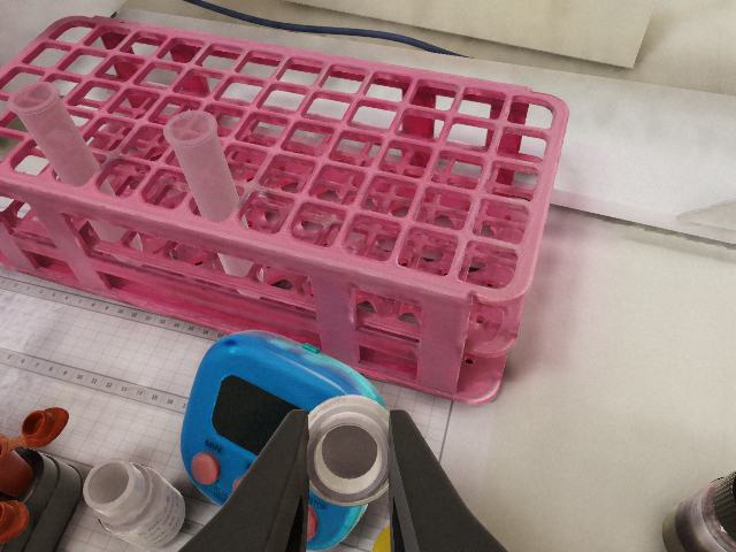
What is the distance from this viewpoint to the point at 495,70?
0.33 metres

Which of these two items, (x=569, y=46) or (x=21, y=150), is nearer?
(x=21, y=150)

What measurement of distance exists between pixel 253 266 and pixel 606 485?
0.15 meters

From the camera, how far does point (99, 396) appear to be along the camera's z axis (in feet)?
0.78

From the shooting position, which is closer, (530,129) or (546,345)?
(530,129)

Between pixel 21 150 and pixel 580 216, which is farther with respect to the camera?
pixel 580 216

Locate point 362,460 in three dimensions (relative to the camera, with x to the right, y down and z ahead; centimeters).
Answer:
(-0.1, 4.6, 14.2)

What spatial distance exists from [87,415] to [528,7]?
32.6cm

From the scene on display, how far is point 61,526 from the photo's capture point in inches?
8.08

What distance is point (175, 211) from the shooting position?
0.20 metres

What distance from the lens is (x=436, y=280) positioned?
0.598 ft

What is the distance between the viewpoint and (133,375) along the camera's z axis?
0.797 ft

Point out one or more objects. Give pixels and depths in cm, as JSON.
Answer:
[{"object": "reddish-orange microtube", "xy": [18, 475], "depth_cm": 18.9}, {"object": "open white vial", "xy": [123, 498], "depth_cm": 17.1}, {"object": "translucent tube", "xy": [52, 129], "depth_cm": 19.7}, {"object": "pink tube rack", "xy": [285, 246], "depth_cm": 19.3}]

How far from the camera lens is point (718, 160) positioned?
0.920ft

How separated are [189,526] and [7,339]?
12.4cm

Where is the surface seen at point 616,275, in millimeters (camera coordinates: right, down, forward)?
(113, 0, 261)

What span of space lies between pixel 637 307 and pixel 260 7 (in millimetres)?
321

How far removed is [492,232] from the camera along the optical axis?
0.915 ft
